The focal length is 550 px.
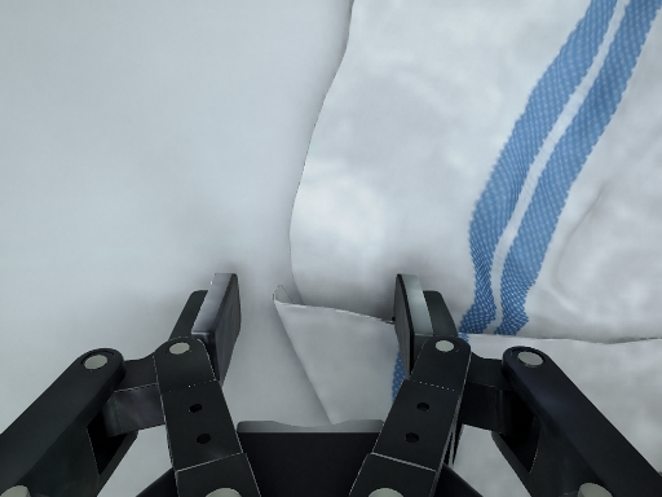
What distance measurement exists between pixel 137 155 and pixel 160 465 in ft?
0.437

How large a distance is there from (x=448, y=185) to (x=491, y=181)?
13 millimetres

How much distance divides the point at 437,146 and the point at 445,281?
0.046 metres

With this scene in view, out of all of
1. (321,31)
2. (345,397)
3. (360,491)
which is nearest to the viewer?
(360,491)

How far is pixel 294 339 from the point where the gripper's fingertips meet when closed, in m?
0.023

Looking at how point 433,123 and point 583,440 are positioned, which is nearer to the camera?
point 583,440

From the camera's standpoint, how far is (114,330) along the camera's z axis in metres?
0.203

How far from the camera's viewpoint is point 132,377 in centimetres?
13.4

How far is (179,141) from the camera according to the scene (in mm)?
174

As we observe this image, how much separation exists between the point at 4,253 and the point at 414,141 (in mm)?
142

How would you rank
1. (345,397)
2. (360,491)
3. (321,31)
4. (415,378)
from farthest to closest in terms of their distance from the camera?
(345,397) > (321,31) > (415,378) > (360,491)

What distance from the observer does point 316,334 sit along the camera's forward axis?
194 millimetres

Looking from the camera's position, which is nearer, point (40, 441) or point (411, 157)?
point (40, 441)

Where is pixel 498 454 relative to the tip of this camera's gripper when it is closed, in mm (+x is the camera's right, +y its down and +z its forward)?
(70, 68, 33)

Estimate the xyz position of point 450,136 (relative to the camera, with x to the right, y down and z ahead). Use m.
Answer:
(0.035, -0.033, 0.163)

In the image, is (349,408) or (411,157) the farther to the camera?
(349,408)

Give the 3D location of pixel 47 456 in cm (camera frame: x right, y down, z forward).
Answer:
(-5.5, 4.0, 10.7)

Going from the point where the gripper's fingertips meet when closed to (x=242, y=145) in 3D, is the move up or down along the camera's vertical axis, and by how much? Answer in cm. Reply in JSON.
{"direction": "up", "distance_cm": 4.6}

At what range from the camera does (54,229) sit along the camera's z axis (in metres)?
0.186

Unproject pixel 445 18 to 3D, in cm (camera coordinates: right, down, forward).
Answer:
(3.1, -6.3, 15.2)

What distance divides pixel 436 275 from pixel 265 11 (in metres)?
0.096

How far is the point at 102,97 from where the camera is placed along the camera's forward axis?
168 millimetres

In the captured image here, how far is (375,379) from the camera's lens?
20.2cm

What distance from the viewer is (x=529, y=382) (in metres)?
0.124

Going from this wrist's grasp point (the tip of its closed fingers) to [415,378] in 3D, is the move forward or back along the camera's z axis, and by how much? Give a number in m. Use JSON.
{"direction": "back", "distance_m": 0.059}

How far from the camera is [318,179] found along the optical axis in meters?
0.177

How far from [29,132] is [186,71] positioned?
0.176 feet
